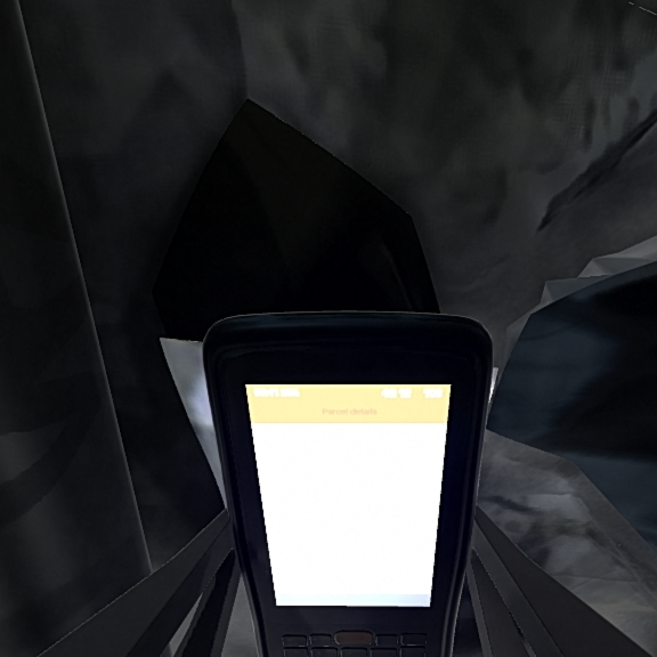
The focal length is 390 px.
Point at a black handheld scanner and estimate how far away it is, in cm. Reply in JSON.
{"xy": [326, 438], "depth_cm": 10.4}
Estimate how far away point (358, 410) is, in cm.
10.1
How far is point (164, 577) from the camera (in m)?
0.09
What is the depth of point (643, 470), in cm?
18.9
